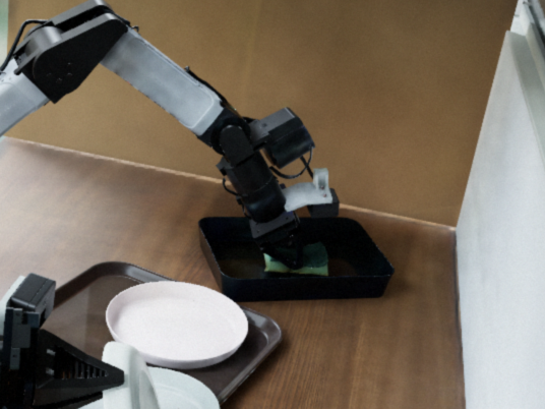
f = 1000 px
> What depth does the camera see the white plate located at [167, 337] at? Round it. Say it as you would aloud.
four feet
> Find the depth of the green sponge located at [318, 263]. Round it. Say it as you would aloud.
five feet
> Distance of the spot at pixel [126, 113] from the lens? Round it. Say it as you would aloud.
six feet
> distance from camera to the spot at pixel [331, 200]? Round it. Say it as you would aloud.
five feet
